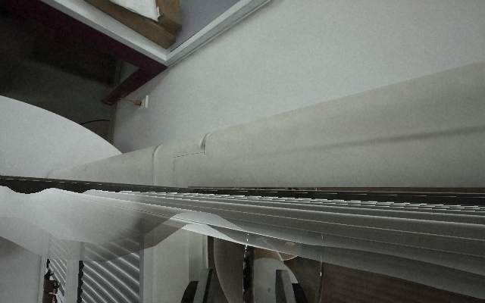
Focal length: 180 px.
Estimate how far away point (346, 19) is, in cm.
39.4
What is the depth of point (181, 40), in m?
0.714
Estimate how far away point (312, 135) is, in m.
0.073
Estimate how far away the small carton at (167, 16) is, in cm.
69.0
